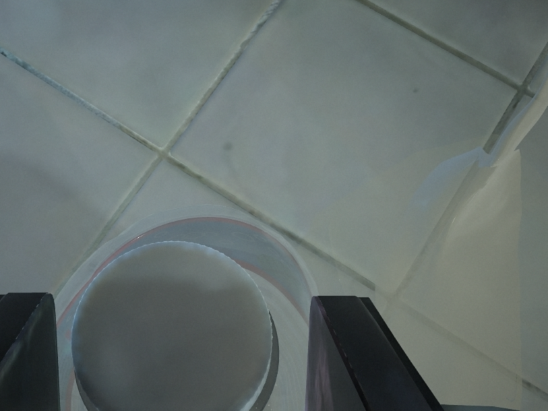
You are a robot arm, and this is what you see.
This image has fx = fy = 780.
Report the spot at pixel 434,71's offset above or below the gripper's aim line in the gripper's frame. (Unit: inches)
1.2 inches up.

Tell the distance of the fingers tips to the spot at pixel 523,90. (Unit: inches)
roughly 11.1 inches

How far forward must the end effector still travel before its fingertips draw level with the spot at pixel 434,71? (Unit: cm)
24.7 centimetres forward.

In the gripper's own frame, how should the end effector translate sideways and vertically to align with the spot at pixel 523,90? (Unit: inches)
5.5 inches right; 0.9 inches up.

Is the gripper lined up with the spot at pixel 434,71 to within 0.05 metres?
Nope

